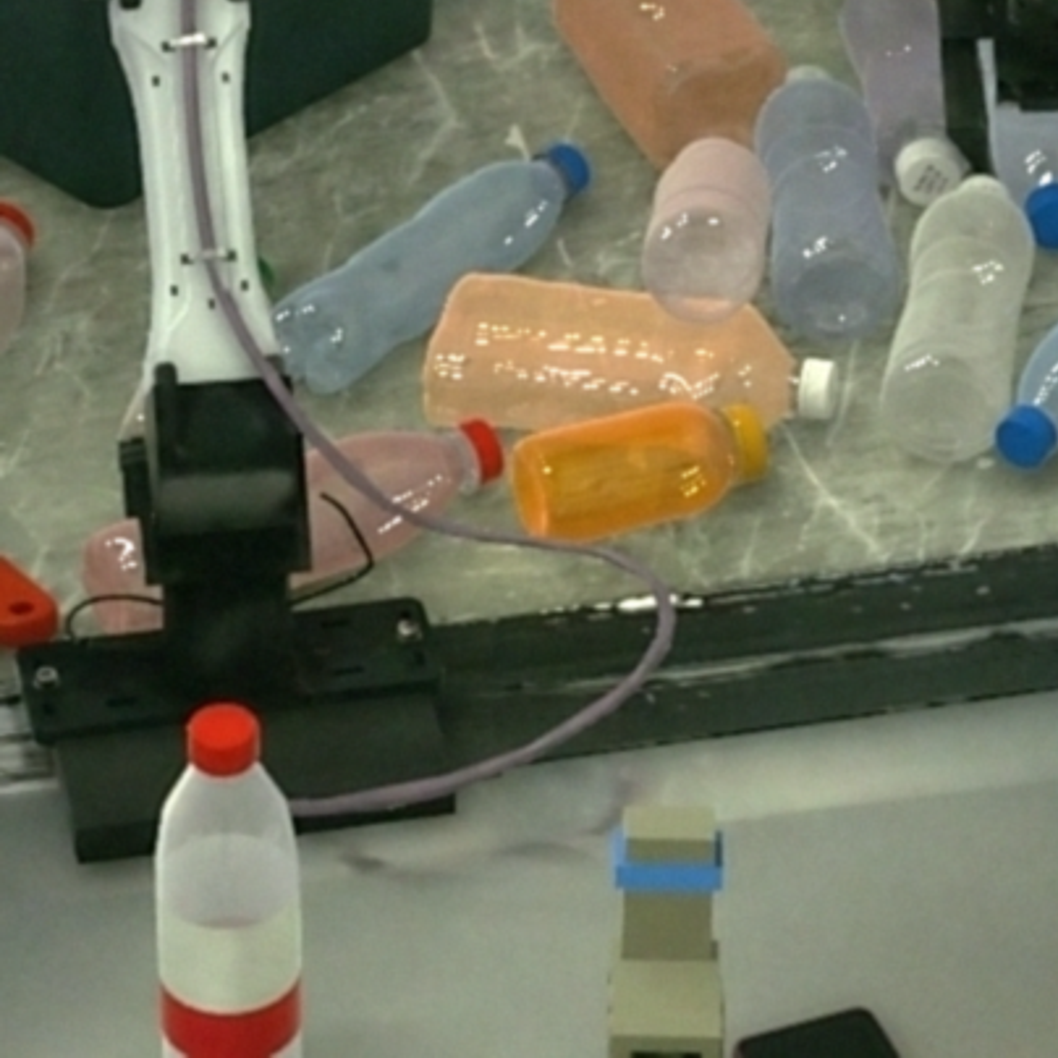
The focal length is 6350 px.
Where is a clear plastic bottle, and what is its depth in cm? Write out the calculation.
Pixel: (949, 326)
Edges: (903, 311), (1015, 335)
Apparent size = √((1015 - 903)² + (335 - 311)²) = 115 px
Real size ≈ 5.9 cm
Depth = focal length × real size / apparent size = 6350 × 5.9 / 115 = 325.8 cm
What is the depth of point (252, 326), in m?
3.008
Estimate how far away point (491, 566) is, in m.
3.183
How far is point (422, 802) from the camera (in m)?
3.008
